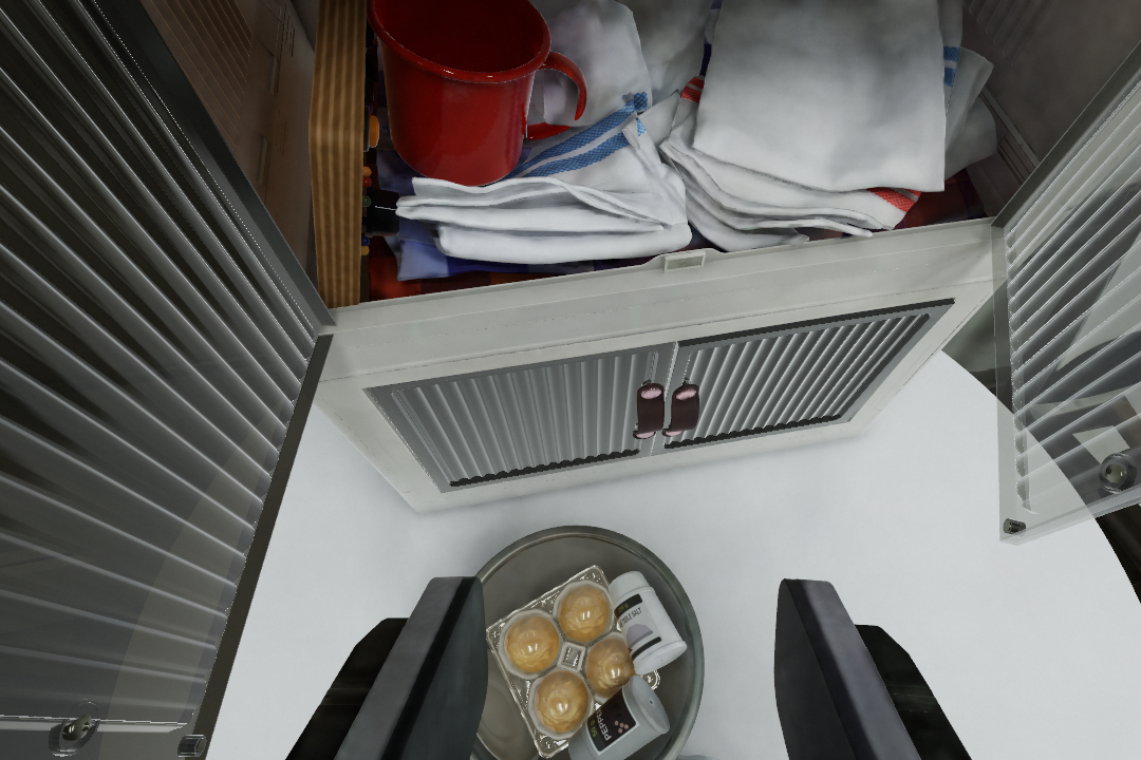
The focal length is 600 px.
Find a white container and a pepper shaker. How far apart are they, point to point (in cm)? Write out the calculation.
White container: at (650, 632), depth ≈ 45.1 cm
Pepper shaker: at (608, 732), depth ≈ 42.8 cm
Gap across the image ≈ 6.9 cm
Depth gap = 45.1 - 42.8 = 2.3 cm
Total distance = √(gap across the image² + depth gap²) = √(6.9² + 2.3²) = 7.3 cm
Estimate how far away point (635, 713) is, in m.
0.426
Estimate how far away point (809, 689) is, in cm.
7.0
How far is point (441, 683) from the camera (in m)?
0.068
